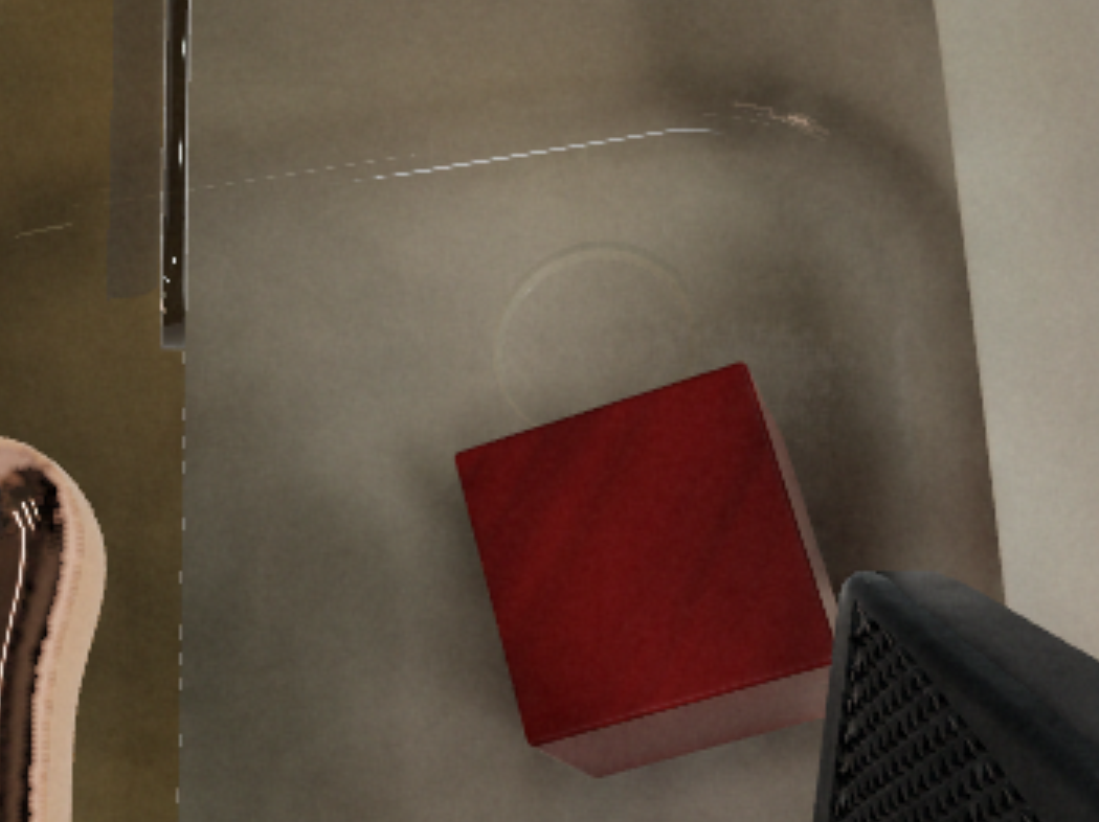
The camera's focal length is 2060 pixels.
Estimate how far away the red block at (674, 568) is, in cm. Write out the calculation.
True size ≈ 5.0 cm
Endpoints: (496, 617), (812, 531)
Size in pixels = sqrt((812 - 496)^2 + (617 - 531)^2) = 327 px
Depth = focal length * true size / size in pixels = 2060 * 5.0 / 327 = 31.5 cm
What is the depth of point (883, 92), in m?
0.352
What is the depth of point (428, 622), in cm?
38.0
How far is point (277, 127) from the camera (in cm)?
40.4
